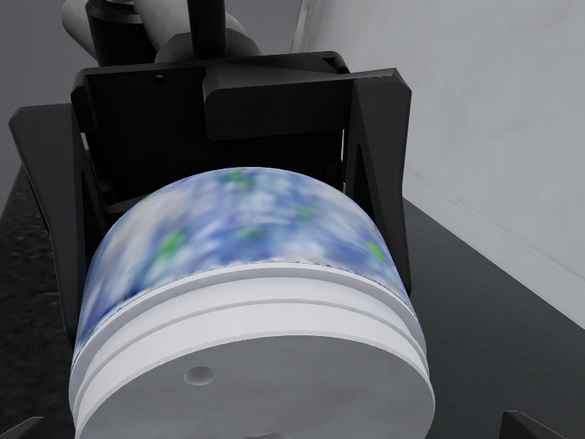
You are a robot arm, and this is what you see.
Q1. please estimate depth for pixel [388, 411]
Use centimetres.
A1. 12.8 cm.

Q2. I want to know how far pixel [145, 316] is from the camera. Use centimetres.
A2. 11.4 cm.

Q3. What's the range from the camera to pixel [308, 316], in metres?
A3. 0.108 m.

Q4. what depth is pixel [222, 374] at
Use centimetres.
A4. 10.9 cm.

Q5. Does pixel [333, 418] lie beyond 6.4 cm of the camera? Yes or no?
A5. Yes.

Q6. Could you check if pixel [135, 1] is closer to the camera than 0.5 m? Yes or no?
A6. Yes.

